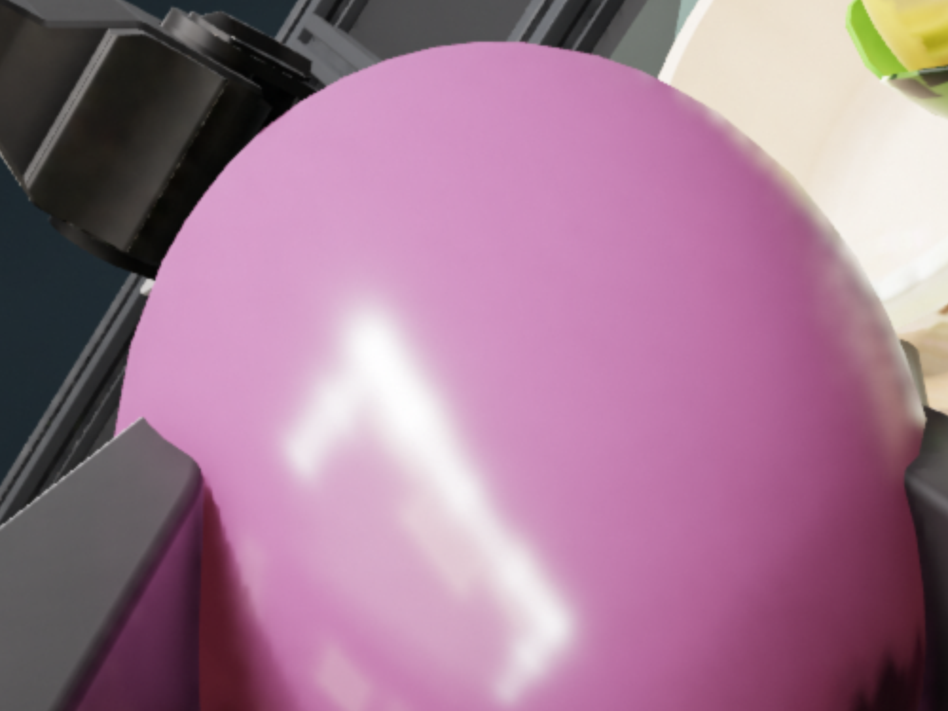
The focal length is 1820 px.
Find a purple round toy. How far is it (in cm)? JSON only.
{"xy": [575, 600], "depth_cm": 8.0}
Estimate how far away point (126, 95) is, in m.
0.568
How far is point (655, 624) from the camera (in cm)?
7.9
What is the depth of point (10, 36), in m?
0.565
